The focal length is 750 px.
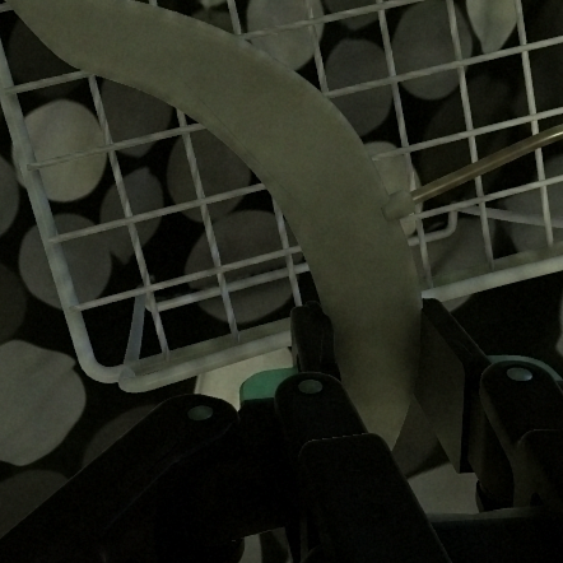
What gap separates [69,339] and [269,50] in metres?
0.20

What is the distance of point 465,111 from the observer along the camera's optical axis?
11.22 inches

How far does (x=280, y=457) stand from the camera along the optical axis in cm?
12.1

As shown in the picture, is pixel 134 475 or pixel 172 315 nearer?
pixel 134 475

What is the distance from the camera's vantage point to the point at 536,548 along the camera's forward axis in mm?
92

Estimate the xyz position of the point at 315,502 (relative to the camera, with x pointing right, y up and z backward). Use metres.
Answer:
(0.004, -0.027, -0.094)

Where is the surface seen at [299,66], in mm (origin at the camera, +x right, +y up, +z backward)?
(10, 121, -412)

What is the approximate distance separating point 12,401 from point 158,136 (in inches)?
9.47

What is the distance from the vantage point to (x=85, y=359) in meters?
0.28

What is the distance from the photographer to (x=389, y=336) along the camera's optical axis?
0.16m

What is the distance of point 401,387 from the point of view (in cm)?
16.7

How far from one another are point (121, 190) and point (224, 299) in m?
0.06

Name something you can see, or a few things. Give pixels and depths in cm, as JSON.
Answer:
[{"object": "white hanger", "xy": [246, 106], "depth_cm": 14.5}]

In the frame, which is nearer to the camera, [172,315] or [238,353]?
[238,353]

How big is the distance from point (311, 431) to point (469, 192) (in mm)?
392

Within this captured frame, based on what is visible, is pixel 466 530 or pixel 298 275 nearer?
pixel 466 530

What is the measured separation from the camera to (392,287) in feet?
0.52

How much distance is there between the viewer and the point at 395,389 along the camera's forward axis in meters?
0.17
